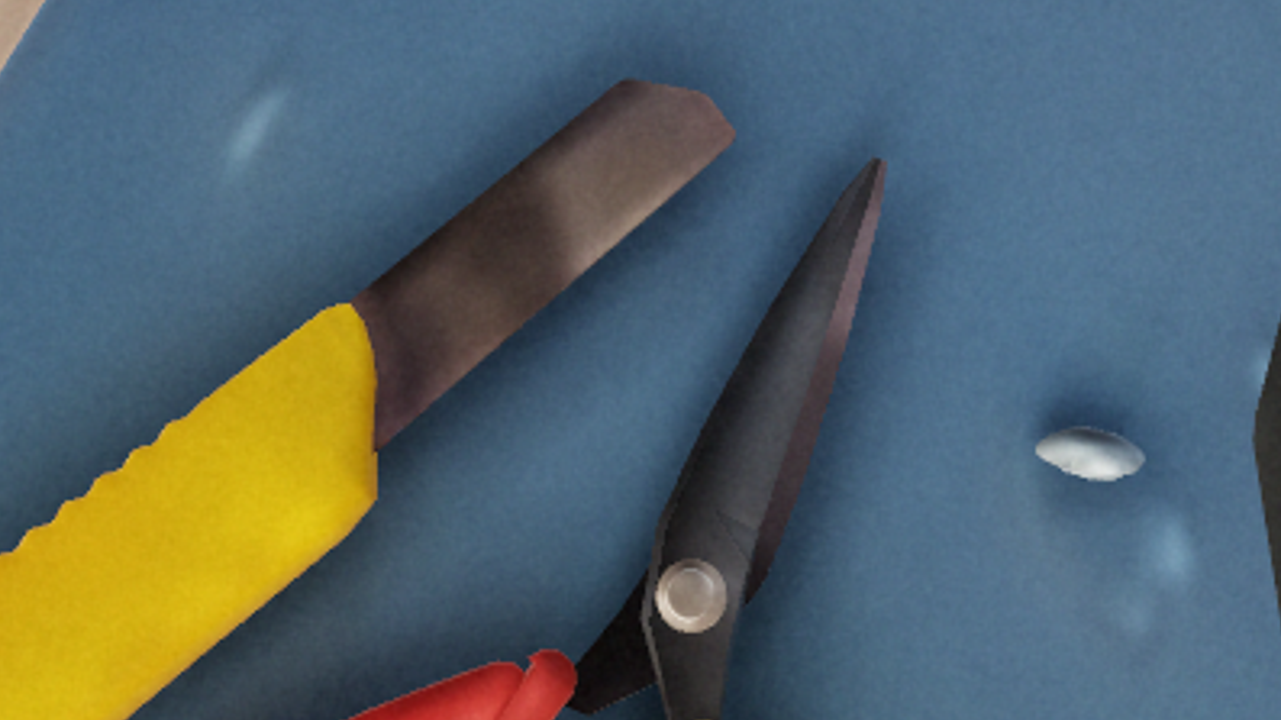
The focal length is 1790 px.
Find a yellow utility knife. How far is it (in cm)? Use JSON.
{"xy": [195, 531], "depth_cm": 22.5}
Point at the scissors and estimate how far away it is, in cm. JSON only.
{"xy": [730, 476], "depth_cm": 23.6}
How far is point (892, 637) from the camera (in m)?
0.24
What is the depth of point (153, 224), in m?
0.26
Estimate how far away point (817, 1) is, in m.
0.27
